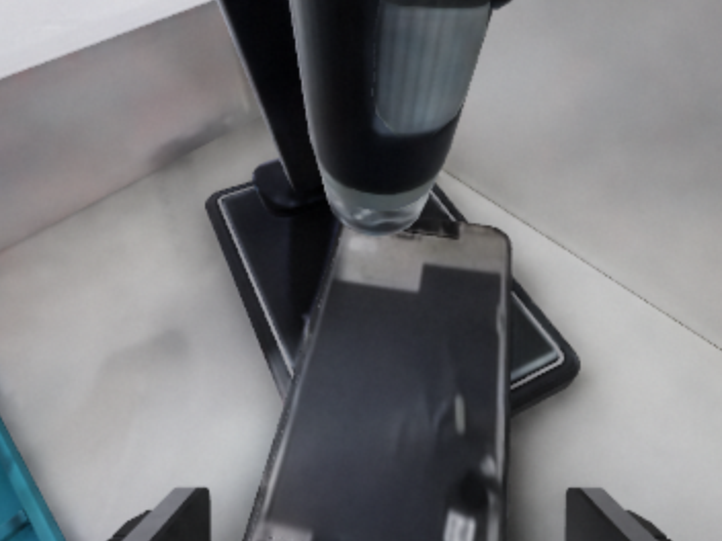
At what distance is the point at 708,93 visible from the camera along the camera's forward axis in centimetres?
12.2

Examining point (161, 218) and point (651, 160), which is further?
point (161, 218)

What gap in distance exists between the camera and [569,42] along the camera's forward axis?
143mm

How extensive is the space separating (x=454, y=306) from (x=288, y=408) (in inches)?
2.62

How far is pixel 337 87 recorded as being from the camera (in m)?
0.073

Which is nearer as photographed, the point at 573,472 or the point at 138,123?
the point at 573,472

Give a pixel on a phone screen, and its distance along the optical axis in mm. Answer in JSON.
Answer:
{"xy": [325, 531], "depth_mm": 118}

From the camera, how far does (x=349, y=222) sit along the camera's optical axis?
4.62 inches

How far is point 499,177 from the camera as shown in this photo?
19.7 cm

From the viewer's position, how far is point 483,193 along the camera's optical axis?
21.0cm

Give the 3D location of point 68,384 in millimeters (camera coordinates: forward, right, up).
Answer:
(160, -101, -40)

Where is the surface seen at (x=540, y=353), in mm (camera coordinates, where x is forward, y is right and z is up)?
(150, 62, -29)

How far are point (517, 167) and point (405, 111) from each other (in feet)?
0.422

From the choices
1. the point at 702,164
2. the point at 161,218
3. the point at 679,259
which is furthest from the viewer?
the point at 161,218

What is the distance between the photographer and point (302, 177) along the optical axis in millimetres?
177

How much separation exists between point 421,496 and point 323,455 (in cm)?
3.0

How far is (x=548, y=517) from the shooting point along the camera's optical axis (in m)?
0.129

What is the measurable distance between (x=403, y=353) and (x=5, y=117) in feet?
0.548
